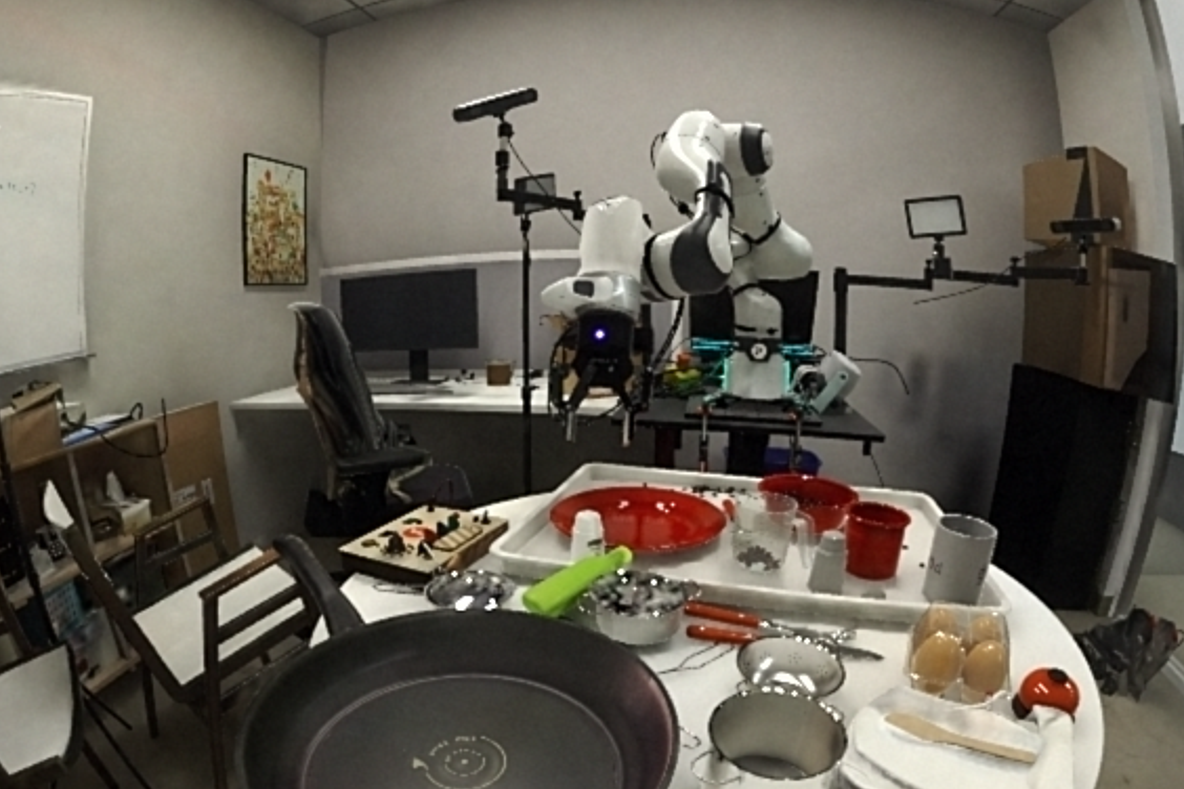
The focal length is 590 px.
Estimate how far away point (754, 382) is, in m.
1.273
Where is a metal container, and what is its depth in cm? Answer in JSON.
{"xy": [754, 762], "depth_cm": 39.9}
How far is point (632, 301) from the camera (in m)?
0.739
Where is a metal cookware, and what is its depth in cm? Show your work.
Position in the image: (614, 590)
Endpoints: (589, 593), (684, 593)
Span in pixels = 684 - 589 = 95 px
Real span ≈ 9.8 cm
Distance from the camera = focal length × real span / span in pixels = 590 × 9.8 / 95 = 60.9 cm
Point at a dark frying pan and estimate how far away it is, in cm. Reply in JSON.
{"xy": [578, 745], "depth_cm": 42.4}
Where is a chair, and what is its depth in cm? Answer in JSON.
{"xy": [3, 760], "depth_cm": 64.4}
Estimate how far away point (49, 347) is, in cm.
134.4
